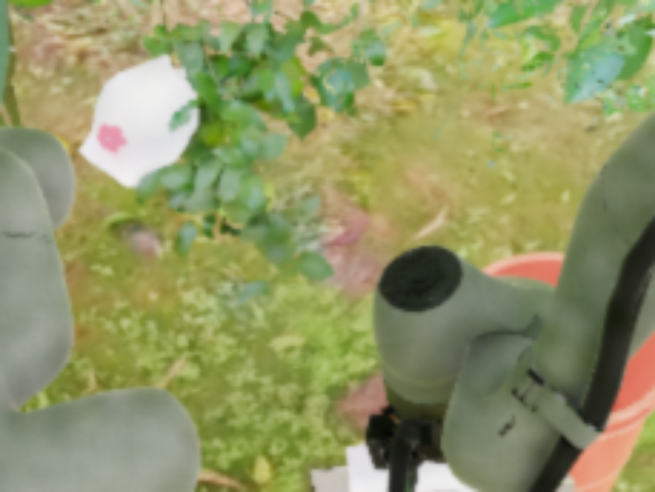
please estimate depth for point [421, 310]
around 1.52 m
How far away from the viewer does point [41, 167] sit?
around 1.70 m
Assess if point [261, 50] is at a larger distance from the camera than point [633, 264]. Return a boolean.
true
Can you tell me whether point [281, 95] or point [410, 350] is closer to the camera?
point [410, 350]
